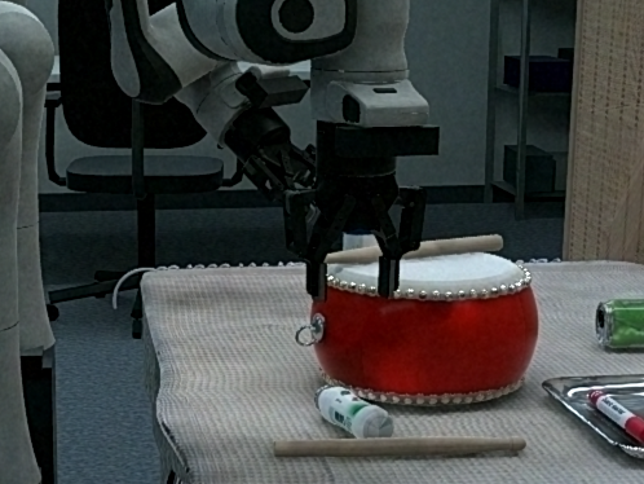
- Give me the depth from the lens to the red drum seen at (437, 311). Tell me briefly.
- Approximately 1.74 m.
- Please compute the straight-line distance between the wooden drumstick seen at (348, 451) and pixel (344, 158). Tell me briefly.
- Best guess: 0.27 m.
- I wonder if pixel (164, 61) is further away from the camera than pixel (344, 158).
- yes
